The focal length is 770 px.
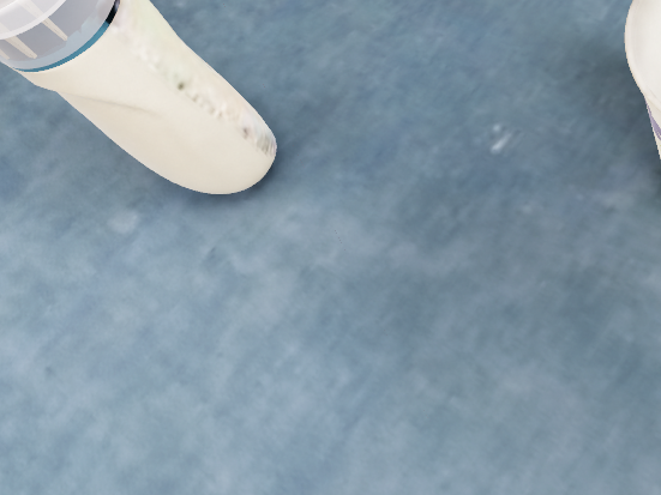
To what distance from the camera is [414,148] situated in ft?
1.075

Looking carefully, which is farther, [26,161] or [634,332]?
[26,161]

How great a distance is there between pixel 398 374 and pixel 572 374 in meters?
0.065

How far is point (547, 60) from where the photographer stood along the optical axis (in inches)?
12.52

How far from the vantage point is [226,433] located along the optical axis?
0.314 meters

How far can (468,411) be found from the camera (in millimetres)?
280

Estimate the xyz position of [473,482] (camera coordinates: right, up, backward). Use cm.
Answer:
(5.1, -8.3, -27.1)

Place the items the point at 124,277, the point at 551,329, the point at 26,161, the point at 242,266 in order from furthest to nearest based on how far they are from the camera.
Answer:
the point at 26,161, the point at 124,277, the point at 242,266, the point at 551,329

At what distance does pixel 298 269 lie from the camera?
0.328 meters

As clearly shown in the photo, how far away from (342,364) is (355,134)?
10.3 cm

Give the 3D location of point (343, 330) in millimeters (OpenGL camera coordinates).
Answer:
(6, -33, -310)

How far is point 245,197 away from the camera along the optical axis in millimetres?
352

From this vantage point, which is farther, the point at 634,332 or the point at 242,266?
the point at 242,266

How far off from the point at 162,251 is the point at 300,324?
0.267 ft

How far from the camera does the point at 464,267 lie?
300 mm

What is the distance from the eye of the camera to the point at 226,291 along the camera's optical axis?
13.29 inches
